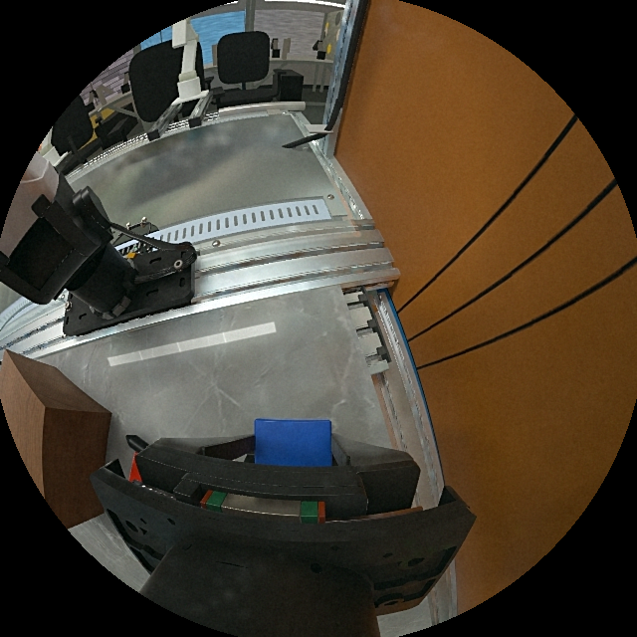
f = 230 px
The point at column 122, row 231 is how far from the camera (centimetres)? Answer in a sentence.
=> Relative to the camera, the point at column 122, row 231 sits at a depth of 13.0 cm.
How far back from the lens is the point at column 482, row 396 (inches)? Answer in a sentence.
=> Relative to the camera, the point at column 482, row 396 sits at a depth of 5.9 in.
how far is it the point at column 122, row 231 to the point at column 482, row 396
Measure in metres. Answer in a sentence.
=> The distance from the point at column 122, row 231 to the point at column 482, row 396 is 0.335 m.
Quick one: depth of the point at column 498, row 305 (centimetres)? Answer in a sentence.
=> The estimated depth of the point at column 498, row 305 from the camera is 12.7 cm.
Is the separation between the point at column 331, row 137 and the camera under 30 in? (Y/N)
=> Y
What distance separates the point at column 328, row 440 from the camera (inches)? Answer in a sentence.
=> From the viewpoint of this photo, the point at column 328, row 440 is 4.4 in away.
